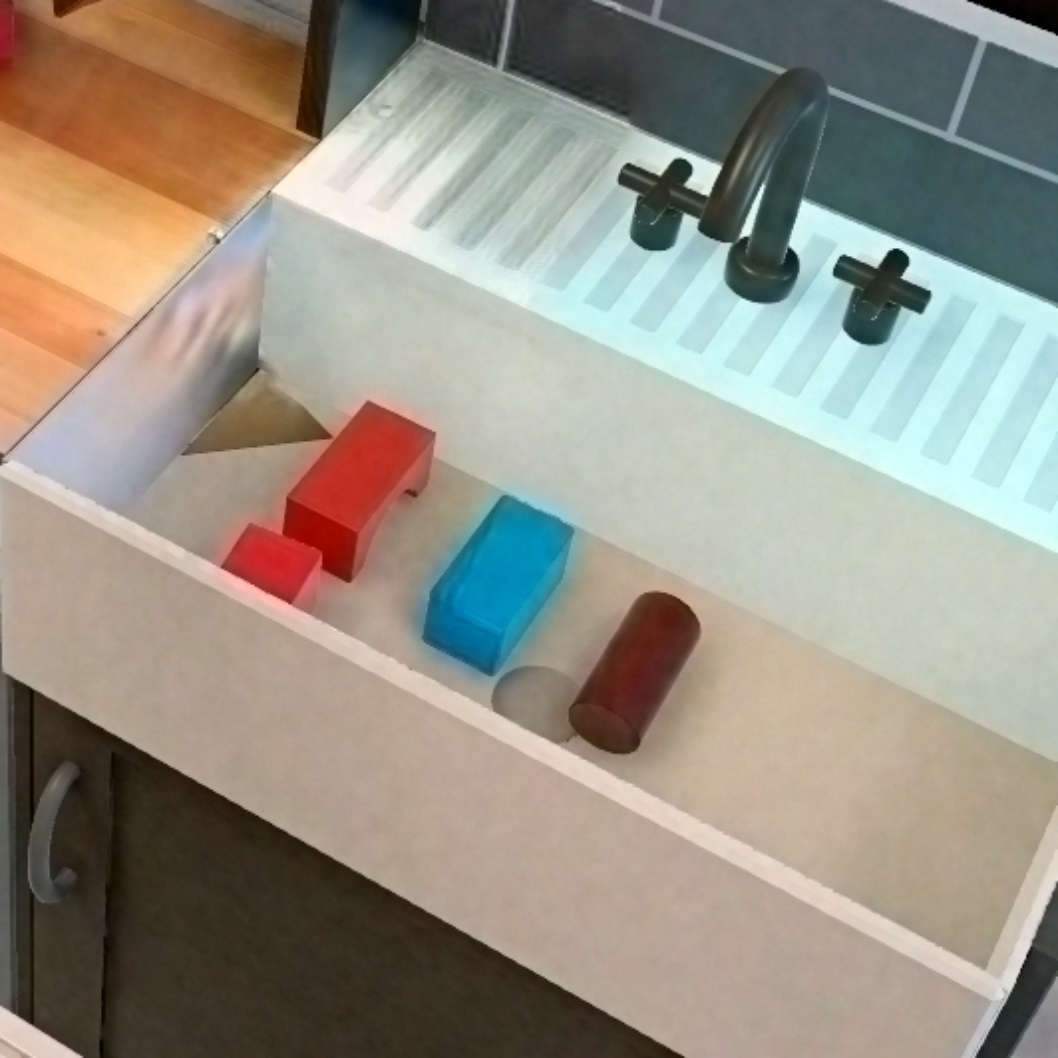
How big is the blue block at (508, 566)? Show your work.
Actual size ≈ 6.2 cm
Edge pixels: (448, 654), (546, 513)
Size in pixels = sqrt((546 - 448)^2 + (654 - 513)^2) = 172 px
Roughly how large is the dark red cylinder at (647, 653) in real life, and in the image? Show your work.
Actual size ≈ 6.0 cm
Edge pixels: (593, 745), (680, 600)
Size in pixels = sqrt((680 - 593)^2 + (745 - 600)^2) = 169 px
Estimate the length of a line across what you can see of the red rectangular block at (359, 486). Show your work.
Actual size ≈ 3.2 cm
Edge pixels: (320, 455), (389, 509)
Size in pixels = sqrt((389 - 320)^2 + (509 - 455)^2) = 88 px
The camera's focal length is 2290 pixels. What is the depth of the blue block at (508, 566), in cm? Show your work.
Distance from the camera = focal length * actual size / size in pixels = 2290 * 6.2 / 172 = 82.5 cm
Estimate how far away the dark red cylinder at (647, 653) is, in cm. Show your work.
Distance from the camera = focal length * actual size / size in pixels = 2290 * 6.0 / 169 = 81.3 cm
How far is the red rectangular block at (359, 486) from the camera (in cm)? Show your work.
Distance from the camera = focal length * actual size / size in pixels = 2290 * 3.2 / 88 = 83.3 cm
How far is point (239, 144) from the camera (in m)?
0.864
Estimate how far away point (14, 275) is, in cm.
80.1
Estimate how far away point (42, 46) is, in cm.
89.9
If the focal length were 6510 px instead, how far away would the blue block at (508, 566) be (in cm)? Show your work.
Distance from the camera = focal length * actual size / size in pixels = 6510 * 6.2 / 172 = 234.7 cm
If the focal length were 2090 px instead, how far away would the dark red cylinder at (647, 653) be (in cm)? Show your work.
Distance from the camera = focal length * actual size / size in pixels = 2090 * 6.0 / 169 = 74.2 cm
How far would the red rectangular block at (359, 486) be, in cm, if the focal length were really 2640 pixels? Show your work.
Distance from the camera = focal length * actual size / size in pixels = 2640 * 3.2 / 88 = 96.0 cm
